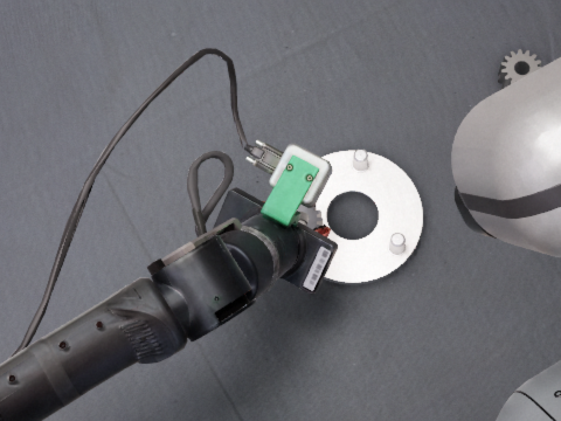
Estimate how far from the lens the surface at x=345, y=206 is. Measure in m. Reply in plain English.
The camera is 1.24 m from the surface at x=345, y=206.

Need depth of the surface at x=87, y=299 from the camera. Measure in m. Reply in plain English.
That's 1.22 m.

Is distance camera to the surface at x=41, y=296 smaller than 2.4 m?
Yes.

